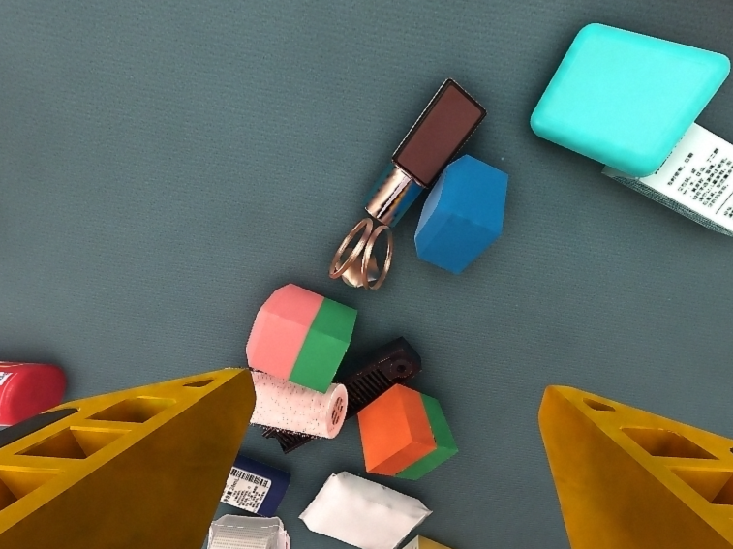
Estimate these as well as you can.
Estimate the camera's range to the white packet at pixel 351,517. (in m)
0.218
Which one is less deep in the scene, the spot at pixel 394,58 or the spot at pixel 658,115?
spot at pixel 658,115
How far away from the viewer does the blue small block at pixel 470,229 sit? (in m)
0.116
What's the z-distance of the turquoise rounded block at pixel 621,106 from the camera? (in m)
0.109
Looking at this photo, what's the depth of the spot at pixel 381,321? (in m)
0.186
